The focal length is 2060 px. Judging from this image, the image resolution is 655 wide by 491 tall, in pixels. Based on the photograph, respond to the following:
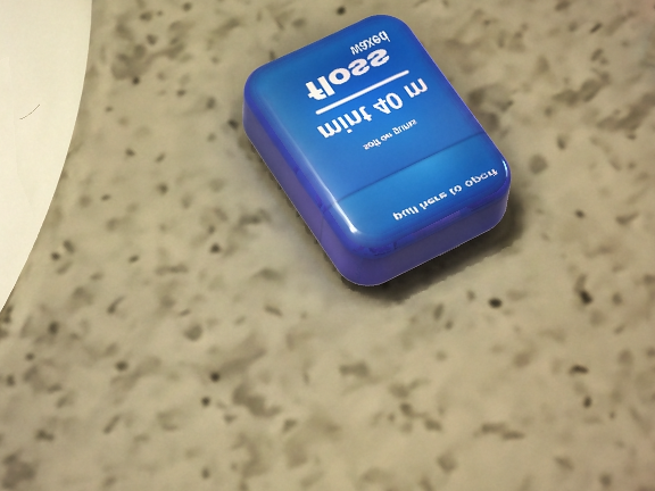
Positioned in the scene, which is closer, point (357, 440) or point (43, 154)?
point (357, 440)

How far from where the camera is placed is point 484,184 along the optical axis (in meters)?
0.423

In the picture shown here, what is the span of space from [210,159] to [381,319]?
0.052 m

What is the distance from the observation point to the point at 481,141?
0.428 metres

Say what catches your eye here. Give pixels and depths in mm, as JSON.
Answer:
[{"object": "blue floss box", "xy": [361, 94], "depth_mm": 431}]

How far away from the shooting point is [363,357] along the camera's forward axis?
0.421 meters

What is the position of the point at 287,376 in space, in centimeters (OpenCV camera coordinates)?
(-0.8, 2.7, 41.8)

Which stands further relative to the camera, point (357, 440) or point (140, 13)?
point (140, 13)

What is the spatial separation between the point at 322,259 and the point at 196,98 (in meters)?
0.048

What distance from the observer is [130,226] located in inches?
17.04

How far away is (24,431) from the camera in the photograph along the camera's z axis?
408 mm

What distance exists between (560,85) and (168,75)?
0.087 m

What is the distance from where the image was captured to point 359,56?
0.436m

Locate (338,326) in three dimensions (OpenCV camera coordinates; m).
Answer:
(0.002, 0.017, 0.424)

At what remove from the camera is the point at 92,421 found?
16.15 inches

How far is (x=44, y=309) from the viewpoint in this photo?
422 millimetres

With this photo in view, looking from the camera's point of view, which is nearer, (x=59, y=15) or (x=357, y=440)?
(x=357, y=440)

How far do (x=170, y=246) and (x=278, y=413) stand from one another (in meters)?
0.044
